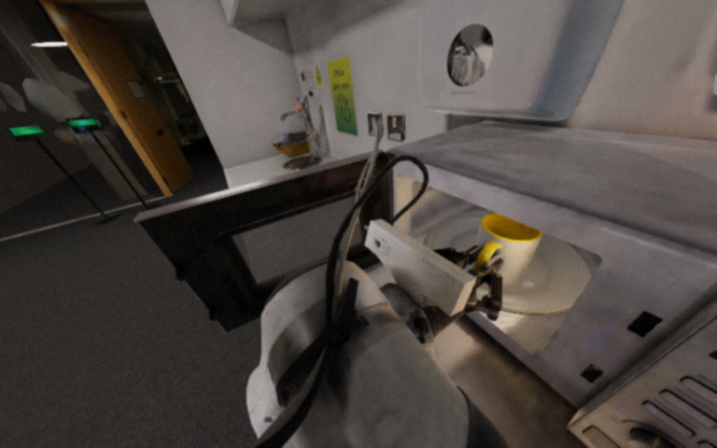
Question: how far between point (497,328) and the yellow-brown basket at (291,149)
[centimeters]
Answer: roughly 128.8 centimetres

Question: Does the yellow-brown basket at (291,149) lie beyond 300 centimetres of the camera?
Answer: nope

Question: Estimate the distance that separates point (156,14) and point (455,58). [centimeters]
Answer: roughly 131.2 centimetres

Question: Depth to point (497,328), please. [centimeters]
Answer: roughly 32.0 centimetres

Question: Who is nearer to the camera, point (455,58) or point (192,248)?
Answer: point (192,248)

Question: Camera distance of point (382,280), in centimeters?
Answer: roughly 47.0 centimetres

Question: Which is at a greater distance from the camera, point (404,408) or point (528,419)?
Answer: point (528,419)

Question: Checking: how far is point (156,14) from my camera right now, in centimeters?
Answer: roughly 93.6 centimetres

